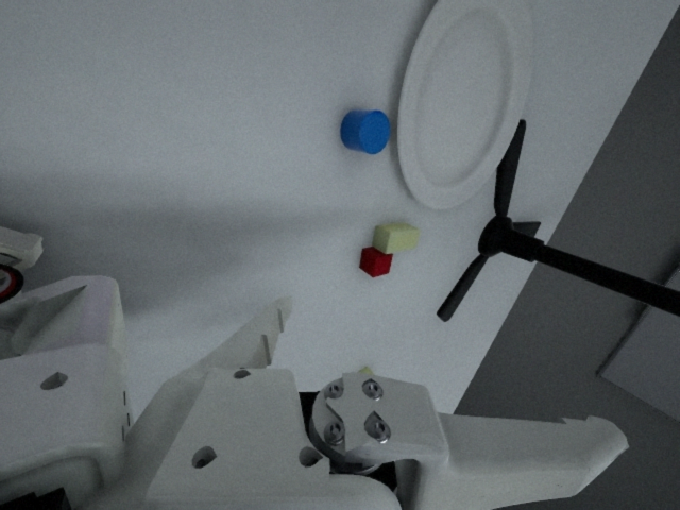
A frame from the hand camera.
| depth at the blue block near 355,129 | 6 inches |
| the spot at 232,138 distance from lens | 6 inches |
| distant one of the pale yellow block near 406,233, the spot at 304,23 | The pale yellow block near 406,233 |
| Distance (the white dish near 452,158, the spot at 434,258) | 5 inches |
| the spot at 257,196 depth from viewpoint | 6 inches |
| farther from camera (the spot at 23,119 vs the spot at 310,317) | The spot at 310,317 |
